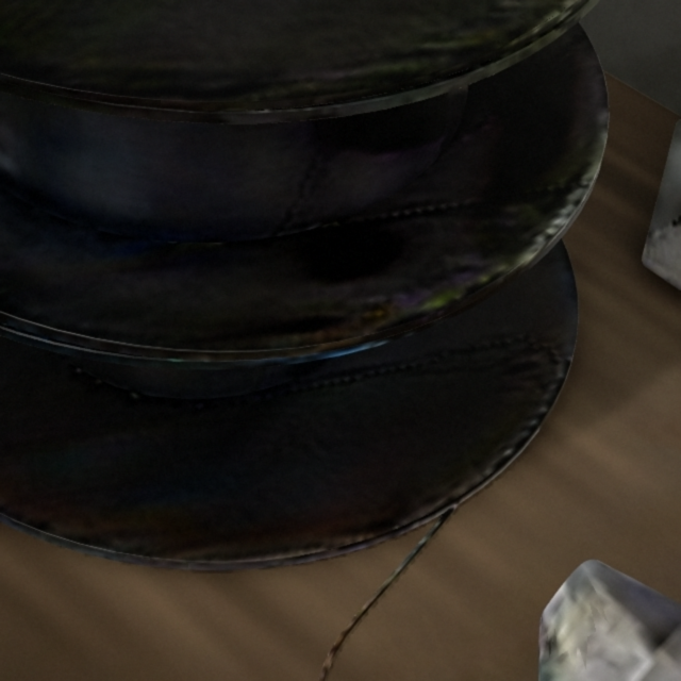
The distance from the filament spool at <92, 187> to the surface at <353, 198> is 2.3 inches.
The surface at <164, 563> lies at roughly 17.6 inches from the camera.
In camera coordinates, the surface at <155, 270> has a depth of 16.3 inches.
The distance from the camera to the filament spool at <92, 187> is 16.4 inches.
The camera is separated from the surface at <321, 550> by 17.8 inches.
